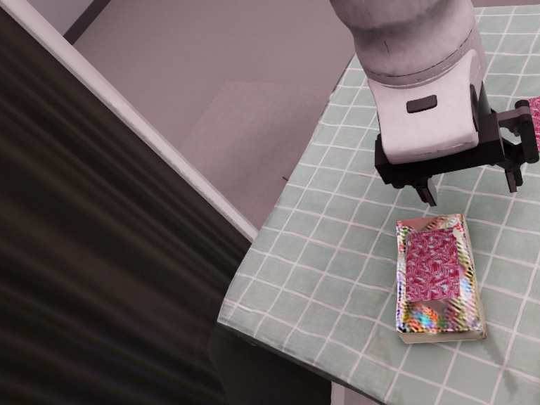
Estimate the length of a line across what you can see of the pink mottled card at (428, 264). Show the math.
Real span ≈ 5.6 cm
Opposite edges: (405, 266), (458, 262)
Span in the image = sqrt((458 - 405)^2 + (266 - 262)^2) = 53 px
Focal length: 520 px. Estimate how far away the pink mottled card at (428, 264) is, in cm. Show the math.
Distance = focal length * real span / span in the image = 520 * 5.6 / 53 = 54.9 cm
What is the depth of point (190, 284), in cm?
70.2
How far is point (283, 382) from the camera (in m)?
0.868
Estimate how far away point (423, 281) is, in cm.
55.3
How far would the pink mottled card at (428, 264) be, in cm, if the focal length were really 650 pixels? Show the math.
Distance = focal length * real span / span in the image = 650 * 5.6 / 53 = 68.7 cm
